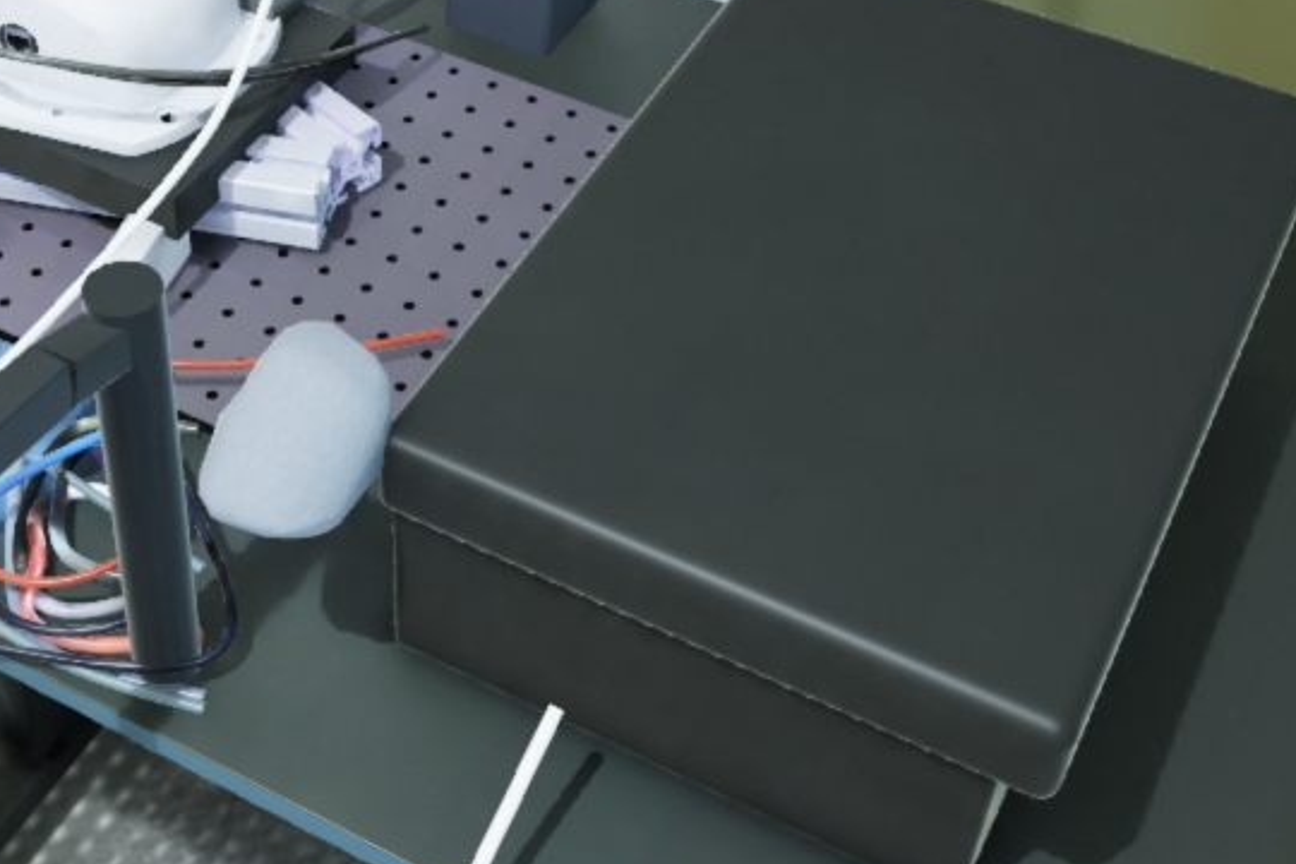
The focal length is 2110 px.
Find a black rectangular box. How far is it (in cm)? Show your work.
Pixel: (877, 351)
Opposite edges: (568, 197), (1196, 458)
Size in pixels = sqrt((1196 - 568)^2 + (458 - 197)^2) = 680 px
True size: about 28.3 cm
Depth = focal length * true size / size in pixels = 2110 * 28.3 / 680 = 87.8 cm
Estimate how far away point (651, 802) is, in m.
0.872
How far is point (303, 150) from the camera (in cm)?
108.6
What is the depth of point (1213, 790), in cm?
87.9
